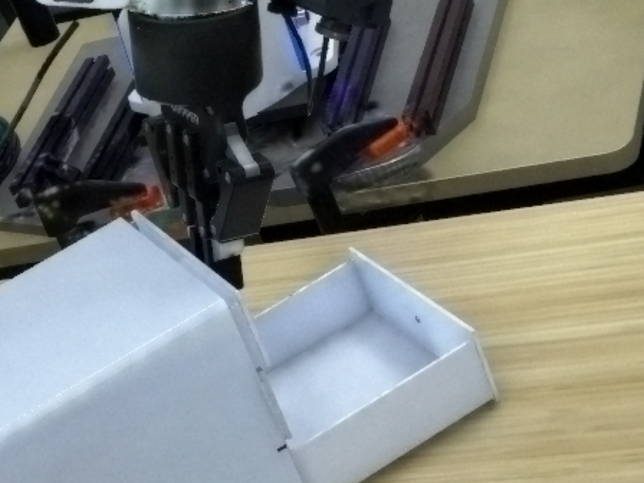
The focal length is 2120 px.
range to the white drawer cabinet at pixel (x=45, y=414) ... 1.16 meters
point (x=554, y=222) camera depth ... 1.47 meters
closer: point (x=391, y=32) or point (x=557, y=308) ... Point (x=557, y=308)
point (x=321, y=404) depth ... 1.36 meters
more distant: point (x=180, y=181) or point (x=276, y=171) ... Point (x=276, y=171)
point (x=419, y=42) camera range ... 1.78 meters
